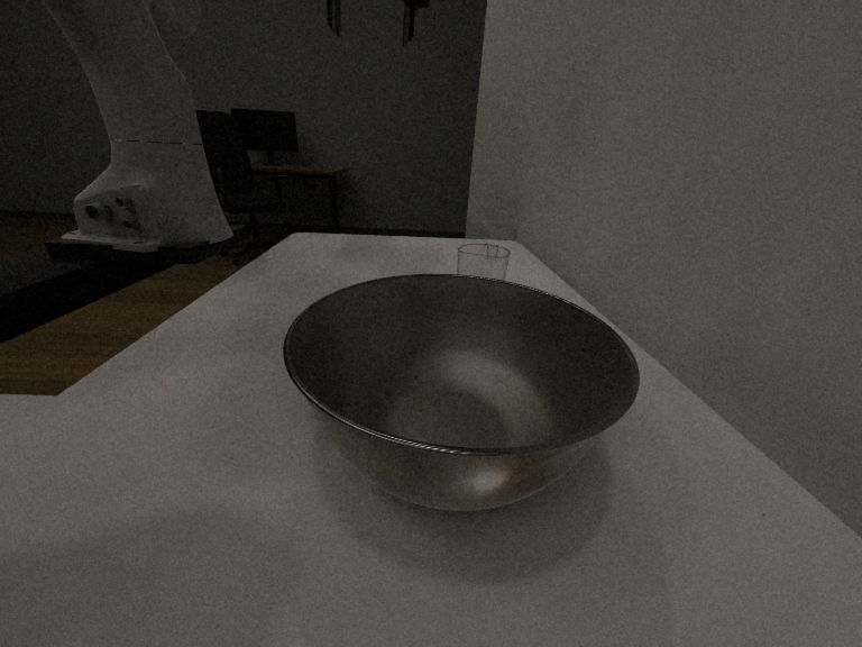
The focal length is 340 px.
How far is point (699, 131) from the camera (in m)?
0.338
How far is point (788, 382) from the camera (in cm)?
25.6
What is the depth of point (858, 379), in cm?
21.7
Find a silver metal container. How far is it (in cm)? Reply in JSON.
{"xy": [473, 367], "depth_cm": 32.6}
